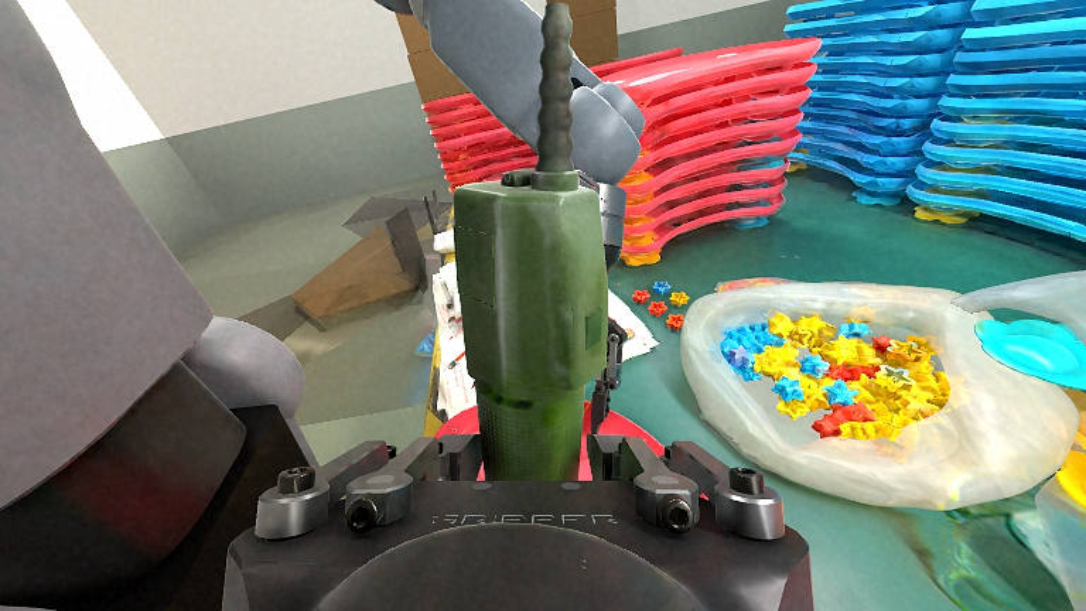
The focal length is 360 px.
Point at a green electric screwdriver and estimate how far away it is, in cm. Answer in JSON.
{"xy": [557, 290], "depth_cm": 9.9}
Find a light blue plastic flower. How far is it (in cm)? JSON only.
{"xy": [1055, 365], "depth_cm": 28.6}
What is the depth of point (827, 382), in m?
0.362
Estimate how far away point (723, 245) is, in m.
0.662
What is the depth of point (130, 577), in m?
0.207
